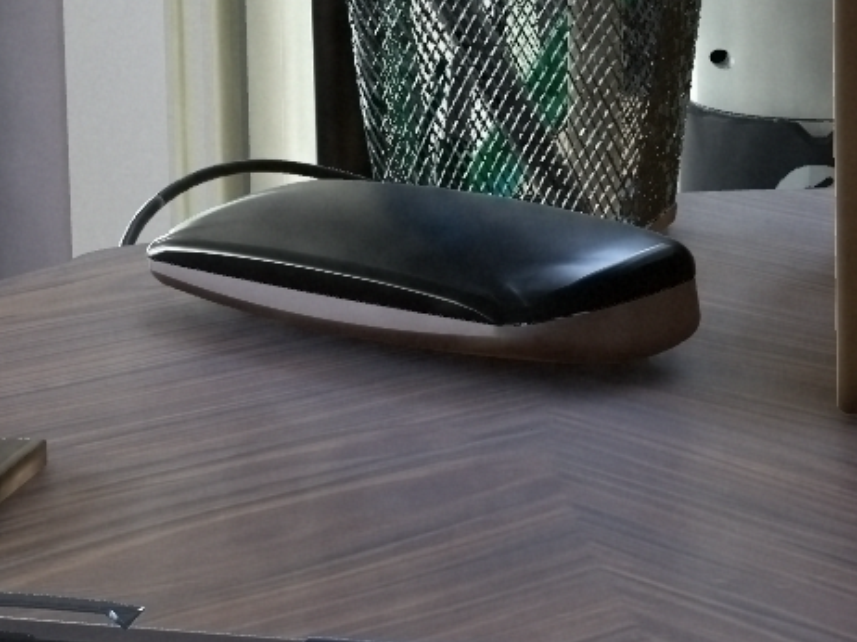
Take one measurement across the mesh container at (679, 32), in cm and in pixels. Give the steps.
True span ≈ 9.5 cm
Opposite edges: (352, 57), (695, 57)
Span in the image = 695 - 352 = 343 px
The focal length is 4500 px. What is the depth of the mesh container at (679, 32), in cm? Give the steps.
Depth = focal length * true span / span in the image = 4500 * 9.5 / 343 = 124.6 cm
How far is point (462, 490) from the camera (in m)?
0.942
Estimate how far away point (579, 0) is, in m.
1.201
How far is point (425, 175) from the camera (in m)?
1.231
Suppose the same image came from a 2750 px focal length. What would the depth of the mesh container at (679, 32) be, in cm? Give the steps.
Depth = focal length * true span / span in the image = 2750 * 9.5 / 343 = 76.2 cm
